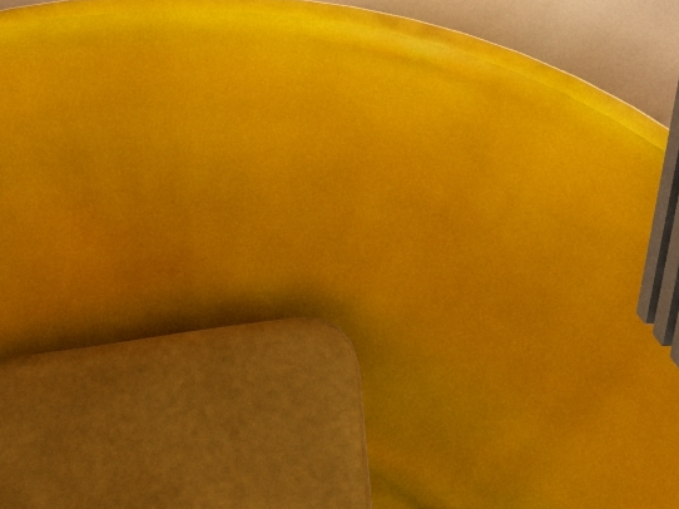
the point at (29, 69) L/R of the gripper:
left
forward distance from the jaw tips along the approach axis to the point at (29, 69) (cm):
4.4
